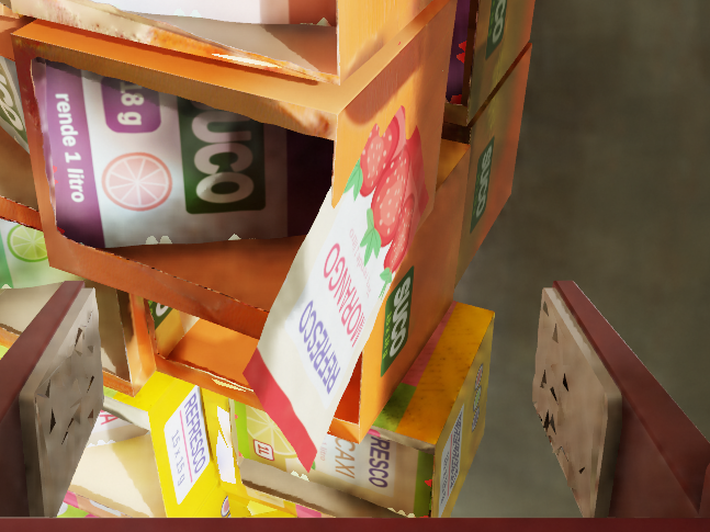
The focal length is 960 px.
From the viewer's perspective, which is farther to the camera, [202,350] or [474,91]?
[202,350]

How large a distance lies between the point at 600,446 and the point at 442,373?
29.3 cm

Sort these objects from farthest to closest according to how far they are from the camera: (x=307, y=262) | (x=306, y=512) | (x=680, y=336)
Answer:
(x=680, y=336)
(x=306, y=512)
(x=307, y=262)

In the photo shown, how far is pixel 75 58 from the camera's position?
27.0cm

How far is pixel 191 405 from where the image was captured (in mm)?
444

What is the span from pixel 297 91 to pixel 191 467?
0.850 ft

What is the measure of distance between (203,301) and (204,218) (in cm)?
3.7

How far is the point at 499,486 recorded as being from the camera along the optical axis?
77.2 centimetres

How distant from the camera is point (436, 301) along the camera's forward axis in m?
0.427

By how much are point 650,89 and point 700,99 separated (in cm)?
2.7

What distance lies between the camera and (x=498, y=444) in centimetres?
74.6

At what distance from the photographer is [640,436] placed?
0.404 ft

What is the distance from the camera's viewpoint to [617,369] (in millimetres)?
136

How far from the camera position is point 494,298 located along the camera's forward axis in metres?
0.665

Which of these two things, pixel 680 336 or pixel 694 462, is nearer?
pixel 694 462

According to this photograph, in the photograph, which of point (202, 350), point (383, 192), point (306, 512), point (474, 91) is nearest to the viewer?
point (383, 192)

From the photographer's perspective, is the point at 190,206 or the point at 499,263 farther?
the point at 499,263

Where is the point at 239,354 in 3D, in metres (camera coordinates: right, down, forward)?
(-0.052, 0.040, 0.431)

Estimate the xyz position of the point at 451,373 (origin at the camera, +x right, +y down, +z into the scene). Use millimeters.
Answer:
(42, 47, 425)

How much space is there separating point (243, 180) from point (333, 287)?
6.7cm

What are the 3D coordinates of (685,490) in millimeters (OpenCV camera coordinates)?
(37, 25, 109)

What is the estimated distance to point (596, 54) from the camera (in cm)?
53.6

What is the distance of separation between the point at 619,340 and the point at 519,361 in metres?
0.552
